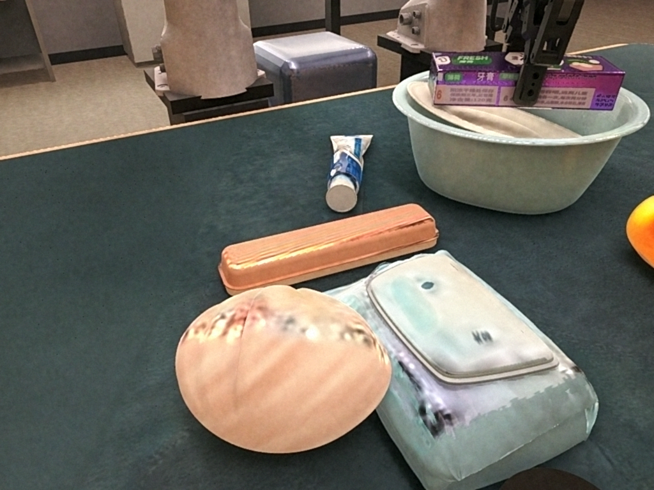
Input: is the purple toothpaste box at (501, 75) further away than 26cm from cam
Output: Yes
Input: For this image, determine the depth of the spot at (205, 38).
Output: That's 76.6cm.
Input: If you measured from the camera, how much farther would the spot at (495, 112) be than the pink toothbrush case at (373, 236)?
Output: Depth difference is 15.8cm.
Input: How far does the spot at (352, 468) lie from the point of view of this shot?
Output: It's about 29.5cm away.
Input: Determine whether the spot at (23, 373) is located at a distance greater than 80cm from the camera.
Output: No
Input: How far from the camera would you say the spot at (486, 355) is?
Output: I'd say 28.9cm.
Input: What's the depth to the spot at (457, 191)?
Output: The camera is 52.5cm from the spot at (457, 191).
Input: How far into the scene is the spot at (615, 381), counting from the camera?
Output: About 34.3cm from the camera.
